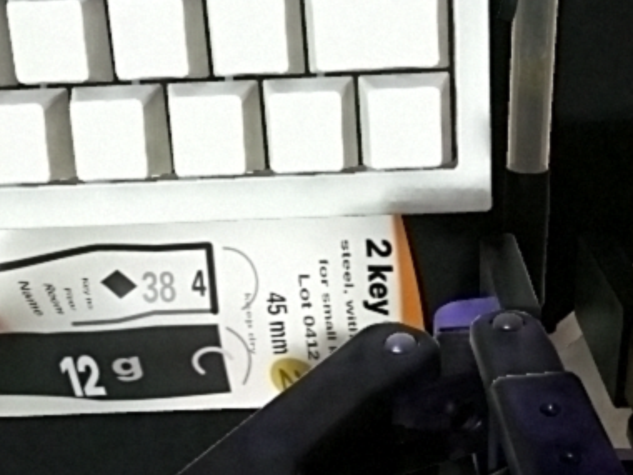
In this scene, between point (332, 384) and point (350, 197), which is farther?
point (350, 197)

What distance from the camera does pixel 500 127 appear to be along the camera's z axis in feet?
0.59

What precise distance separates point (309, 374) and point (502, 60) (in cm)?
9.8

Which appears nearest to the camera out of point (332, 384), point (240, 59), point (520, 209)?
point (332, 384)

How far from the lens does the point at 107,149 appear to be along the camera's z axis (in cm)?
15.2

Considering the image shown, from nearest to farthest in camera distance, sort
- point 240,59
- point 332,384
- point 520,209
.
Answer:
point 332,384, point 240,59, point 520,209

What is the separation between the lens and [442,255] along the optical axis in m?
0.20

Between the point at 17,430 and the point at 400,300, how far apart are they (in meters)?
0.12

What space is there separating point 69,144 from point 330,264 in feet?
0.23

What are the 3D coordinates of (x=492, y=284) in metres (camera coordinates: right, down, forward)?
(0.034, 0.009, 0.144)

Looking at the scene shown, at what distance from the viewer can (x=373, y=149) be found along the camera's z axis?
0.476ft

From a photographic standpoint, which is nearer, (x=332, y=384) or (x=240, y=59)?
(x=332, y=384)

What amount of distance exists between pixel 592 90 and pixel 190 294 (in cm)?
11.3

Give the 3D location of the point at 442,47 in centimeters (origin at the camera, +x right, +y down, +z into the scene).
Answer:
(2.4, -3.7, 14.2)

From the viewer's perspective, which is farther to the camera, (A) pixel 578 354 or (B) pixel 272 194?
(A) pixel 578 354

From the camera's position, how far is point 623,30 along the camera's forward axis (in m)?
0.17

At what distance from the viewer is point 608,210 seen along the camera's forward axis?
185 millimetres

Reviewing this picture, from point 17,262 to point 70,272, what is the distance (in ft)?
0.04

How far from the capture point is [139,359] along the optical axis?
0.21m

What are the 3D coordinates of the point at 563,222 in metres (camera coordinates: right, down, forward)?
(0.064, -0.004, 0.188)

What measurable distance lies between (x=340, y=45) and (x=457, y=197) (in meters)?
0.04

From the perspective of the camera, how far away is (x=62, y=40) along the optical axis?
0.15m

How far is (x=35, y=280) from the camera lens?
0.20 m
